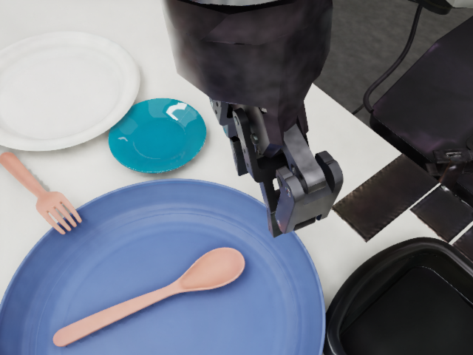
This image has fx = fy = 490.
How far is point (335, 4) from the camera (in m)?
1.863
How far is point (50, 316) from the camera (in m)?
0.396
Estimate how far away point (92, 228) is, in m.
0.431
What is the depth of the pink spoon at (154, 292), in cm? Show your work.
Actual span ≈ 16.1 cm
Edges: (55, 332), (243, 257)
Span in the image = sqrt((243 - 55)^2 + (332 - 257)^2) = 202 px
Depth = focal length * actual span / span in the image = 490 * 16.1 / 202 = 39.1 cm
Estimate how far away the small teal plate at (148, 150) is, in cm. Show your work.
Actual span ≈ 9.9 cm
Edges: (108, 135), (206, 135)
Span in the image = 206 - 108 = 98 px
Depth = focal length * actual span / span in the image = 490 * 9.9 / 98 = 49.5 cm
